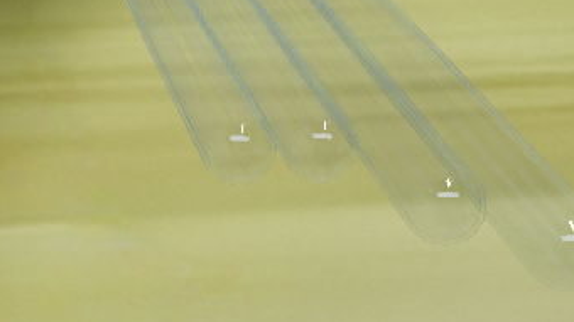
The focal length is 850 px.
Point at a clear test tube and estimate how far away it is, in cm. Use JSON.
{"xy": [208, 81], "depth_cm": 17.7}
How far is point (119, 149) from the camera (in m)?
0.18
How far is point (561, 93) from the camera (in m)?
0.20
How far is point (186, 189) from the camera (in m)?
0.17
